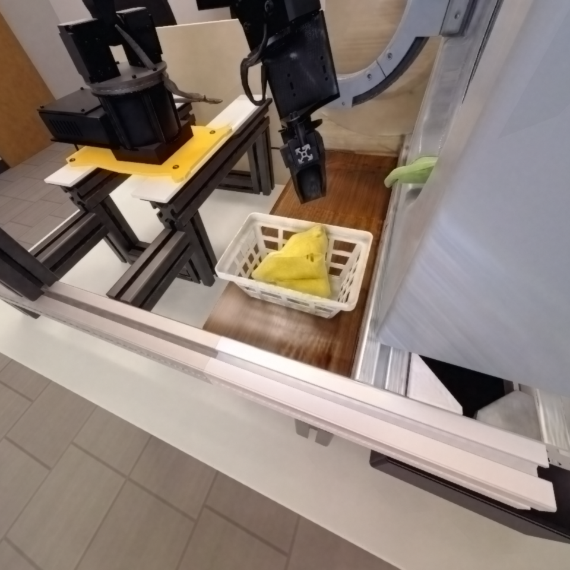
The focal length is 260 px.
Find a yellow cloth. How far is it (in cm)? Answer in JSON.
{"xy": [291, 266], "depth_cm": 30.4}
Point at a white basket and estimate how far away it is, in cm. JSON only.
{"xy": [262, 291], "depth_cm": 32.9}
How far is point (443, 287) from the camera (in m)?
0.156
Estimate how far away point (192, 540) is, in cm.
84.6
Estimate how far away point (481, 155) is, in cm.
10.0
